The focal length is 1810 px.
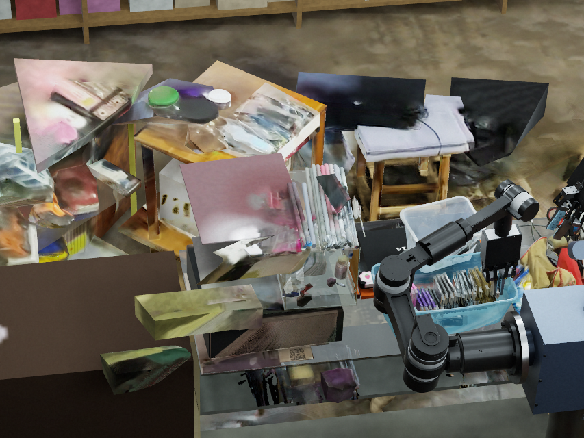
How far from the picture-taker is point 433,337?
403.2 cm

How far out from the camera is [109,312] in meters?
4.666

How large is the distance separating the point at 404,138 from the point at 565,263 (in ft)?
5.611

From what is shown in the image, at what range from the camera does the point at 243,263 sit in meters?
4.401

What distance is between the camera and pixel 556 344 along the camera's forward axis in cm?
400.9

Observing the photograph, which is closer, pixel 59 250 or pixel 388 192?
pixel 59 250

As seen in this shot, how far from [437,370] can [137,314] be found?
83.3cm

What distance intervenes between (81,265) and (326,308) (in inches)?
27.73

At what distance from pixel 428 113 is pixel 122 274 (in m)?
2.027

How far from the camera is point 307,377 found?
4803mm

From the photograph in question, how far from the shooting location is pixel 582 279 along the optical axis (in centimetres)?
468.8

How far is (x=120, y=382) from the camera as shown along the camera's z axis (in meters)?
4.424

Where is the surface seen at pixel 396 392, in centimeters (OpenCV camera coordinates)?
(27.7, 46.2, 480.3)

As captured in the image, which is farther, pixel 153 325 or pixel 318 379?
pixel 318 379

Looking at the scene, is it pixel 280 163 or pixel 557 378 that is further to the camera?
pixel 280 163

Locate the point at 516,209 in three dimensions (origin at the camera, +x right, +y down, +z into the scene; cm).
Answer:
(54.1, -2.4, 434.5)

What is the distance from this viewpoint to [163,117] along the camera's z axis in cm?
581.3
